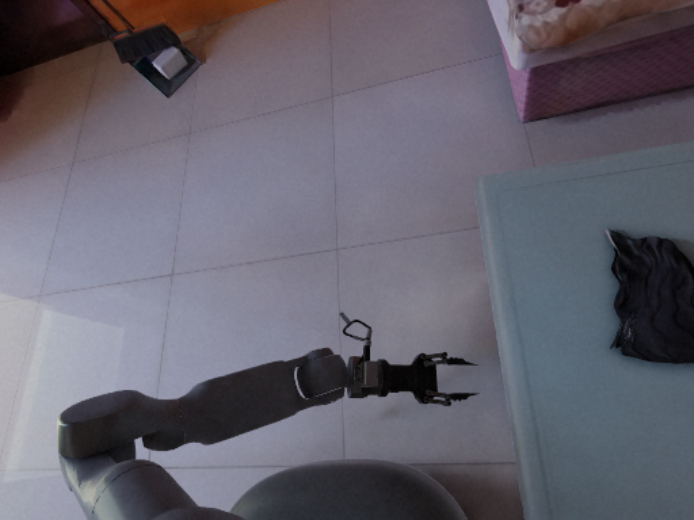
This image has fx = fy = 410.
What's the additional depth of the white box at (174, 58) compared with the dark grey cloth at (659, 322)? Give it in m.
1.17 metres.
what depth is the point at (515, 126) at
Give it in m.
1.23 metres.
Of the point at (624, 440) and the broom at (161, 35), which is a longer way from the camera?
The broom at (161, 35).
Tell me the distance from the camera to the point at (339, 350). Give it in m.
1.16 metres.
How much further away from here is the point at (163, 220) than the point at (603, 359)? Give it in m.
0.94 metres.
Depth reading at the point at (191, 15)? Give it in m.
1.81 metres.
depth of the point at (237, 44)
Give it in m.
1.75 metres.
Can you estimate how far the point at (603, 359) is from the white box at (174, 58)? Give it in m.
1.88 metres.
